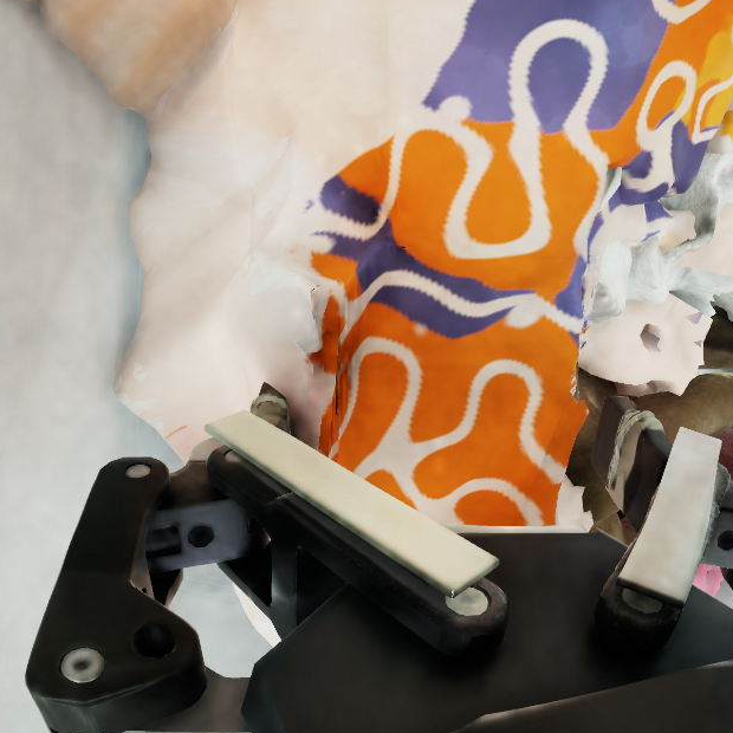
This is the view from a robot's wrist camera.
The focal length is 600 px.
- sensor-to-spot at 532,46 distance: 4 in
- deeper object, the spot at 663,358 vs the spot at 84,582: The spot at 663,358
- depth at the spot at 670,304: 7 in
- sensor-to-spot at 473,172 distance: 4 in
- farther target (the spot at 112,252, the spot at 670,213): The spot at 112,252
